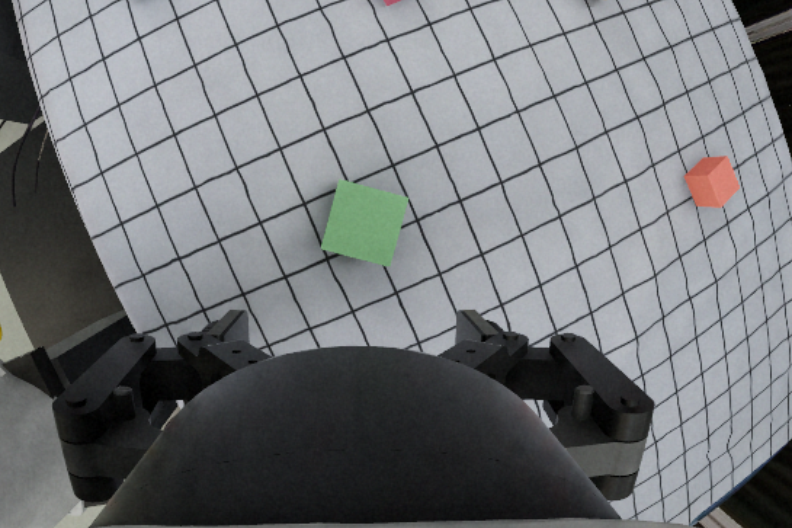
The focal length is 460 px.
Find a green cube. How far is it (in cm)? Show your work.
Position in the image: (355, 217)
Endpoints: (355, 257), (374, 187)
Apparent span = sqrt((374 - 355)^2 + (257 - 187)^2) = 73 px
Real span ≈ 4.9 cm
Depth = focal length * real span / apparent span = 460 * 4.9 / 73 = 30.9 cm
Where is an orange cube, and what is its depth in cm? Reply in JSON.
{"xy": [705, 179], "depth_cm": 34.0}
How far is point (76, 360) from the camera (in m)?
0.396
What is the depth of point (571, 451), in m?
0.082
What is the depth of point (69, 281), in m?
0.868
